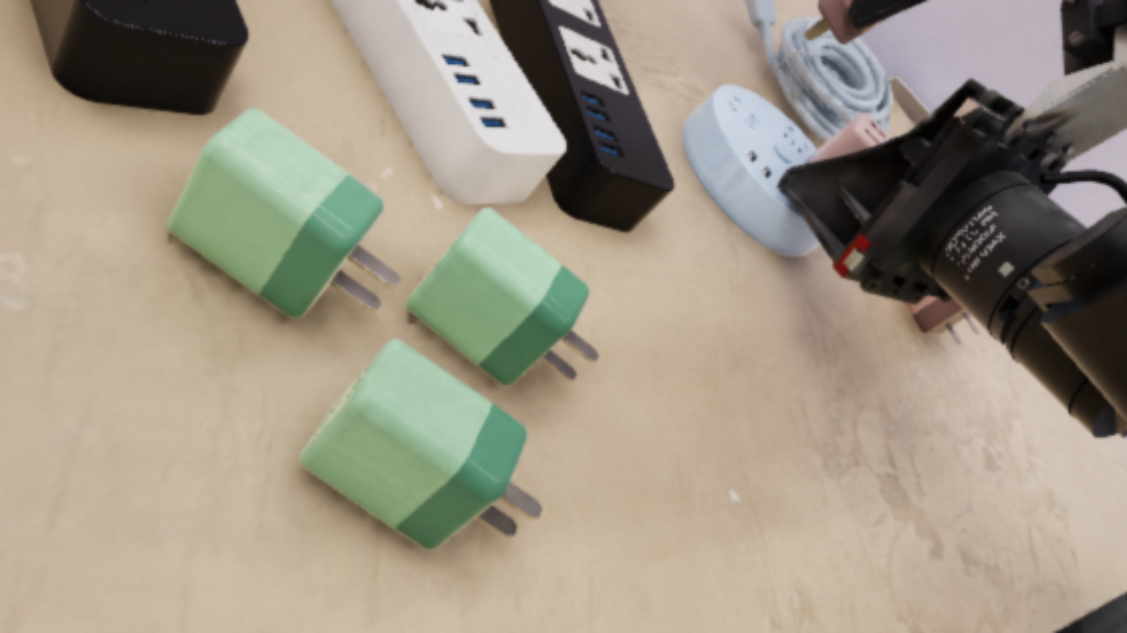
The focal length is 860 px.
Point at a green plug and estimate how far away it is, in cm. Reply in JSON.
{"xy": [480, 317], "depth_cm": 27.7}
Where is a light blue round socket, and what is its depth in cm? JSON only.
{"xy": [746, 125], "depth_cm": 49.5}
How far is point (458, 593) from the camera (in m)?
0.24
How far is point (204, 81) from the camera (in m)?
0.27
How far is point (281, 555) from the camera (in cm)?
21.6
